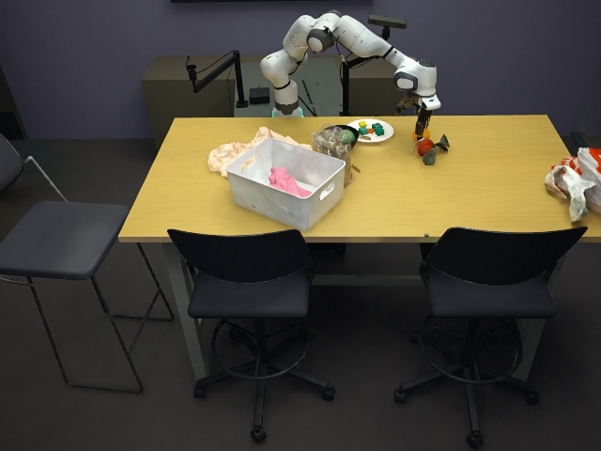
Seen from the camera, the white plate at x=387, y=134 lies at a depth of 2.6 m.
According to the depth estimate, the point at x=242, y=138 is 2.7 m from the camera.
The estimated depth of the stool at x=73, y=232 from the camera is 2.6 m.
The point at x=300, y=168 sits 2.4 m from the camera.
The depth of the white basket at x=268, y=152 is 2.4 m.
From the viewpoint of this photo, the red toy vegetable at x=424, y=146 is 2.5 m away.
